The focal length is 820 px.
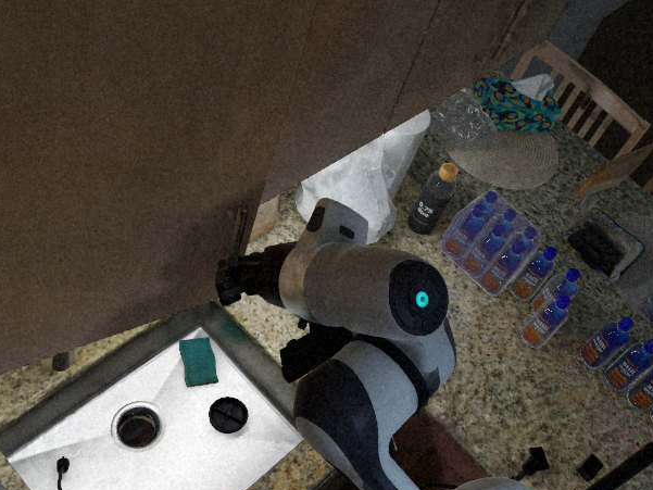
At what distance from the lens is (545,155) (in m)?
2.191

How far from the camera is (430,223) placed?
2050 mm

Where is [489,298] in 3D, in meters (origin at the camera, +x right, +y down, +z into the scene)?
(0.409, 0.133, 2.025)

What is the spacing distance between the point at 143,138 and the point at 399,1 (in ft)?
1.542

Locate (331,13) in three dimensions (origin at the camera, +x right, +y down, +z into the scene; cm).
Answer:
(0.8, -28.6, 100.3)

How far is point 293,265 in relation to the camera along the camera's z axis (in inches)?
33.57

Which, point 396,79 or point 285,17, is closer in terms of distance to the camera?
point 285,17

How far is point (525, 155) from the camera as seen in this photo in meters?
2.171

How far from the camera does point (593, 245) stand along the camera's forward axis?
6.475 ft

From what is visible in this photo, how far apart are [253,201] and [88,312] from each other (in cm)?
23.9

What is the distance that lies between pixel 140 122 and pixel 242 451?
1.182 metres

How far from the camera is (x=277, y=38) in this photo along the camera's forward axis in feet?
2.553

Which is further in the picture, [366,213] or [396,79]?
[366,213]

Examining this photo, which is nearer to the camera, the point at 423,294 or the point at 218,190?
the point at 423,294

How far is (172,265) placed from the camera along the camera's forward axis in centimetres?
102.8

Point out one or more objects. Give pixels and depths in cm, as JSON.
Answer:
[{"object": "dark rectangular container", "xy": [618, 256], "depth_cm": 196.9}]

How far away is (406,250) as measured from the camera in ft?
6.731

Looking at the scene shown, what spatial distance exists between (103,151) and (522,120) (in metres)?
1.602
